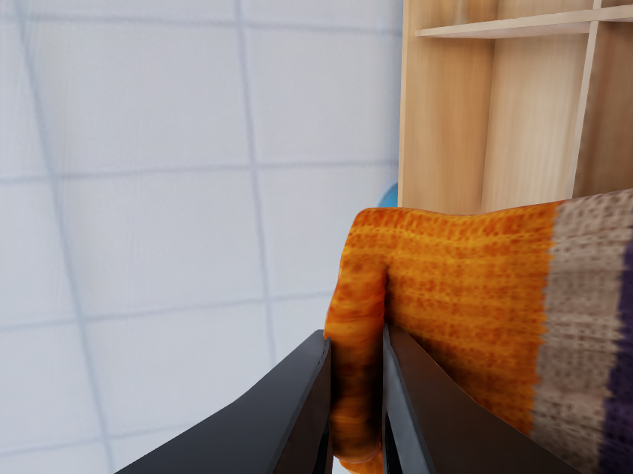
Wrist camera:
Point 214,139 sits 22.0 cm from the camera.
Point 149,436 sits 25.4 cm from the camera.
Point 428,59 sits 20.2 cm from the camera.
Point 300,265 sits 24.4 cm from the camera.
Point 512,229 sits 6.7 cm from the camera.
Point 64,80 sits 20.3 cm from the camera.
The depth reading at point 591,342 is 5.9 cm.
